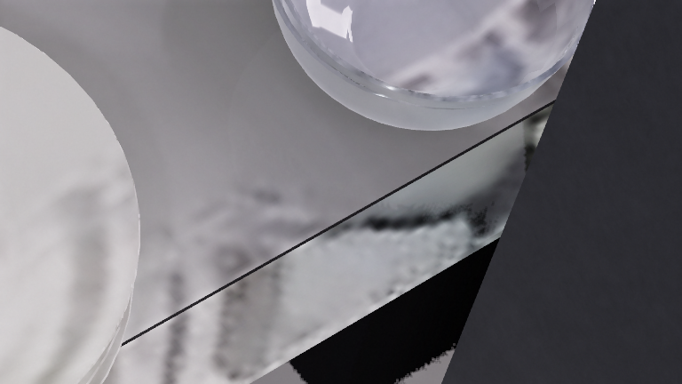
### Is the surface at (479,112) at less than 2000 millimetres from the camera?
Yes

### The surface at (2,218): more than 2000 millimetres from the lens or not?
No

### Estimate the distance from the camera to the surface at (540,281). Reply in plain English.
1145 millimetres from the camera.

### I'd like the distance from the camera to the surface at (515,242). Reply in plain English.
Looks like 1147 millimetres.

